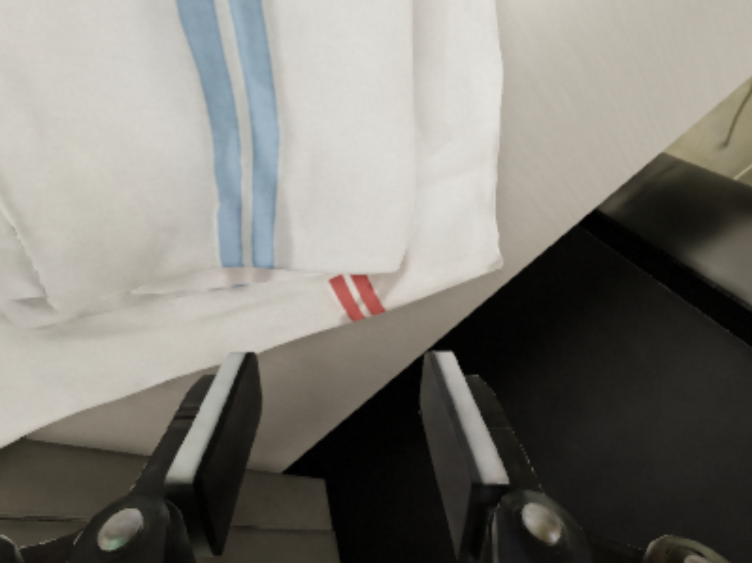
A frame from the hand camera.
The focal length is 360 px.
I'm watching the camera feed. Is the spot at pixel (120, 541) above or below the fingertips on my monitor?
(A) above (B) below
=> B
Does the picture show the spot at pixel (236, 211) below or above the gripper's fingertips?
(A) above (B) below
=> A
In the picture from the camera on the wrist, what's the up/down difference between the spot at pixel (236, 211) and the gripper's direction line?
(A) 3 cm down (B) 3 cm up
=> B
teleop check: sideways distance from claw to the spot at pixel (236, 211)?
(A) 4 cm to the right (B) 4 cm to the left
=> B
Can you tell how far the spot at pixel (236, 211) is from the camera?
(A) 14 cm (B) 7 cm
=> A
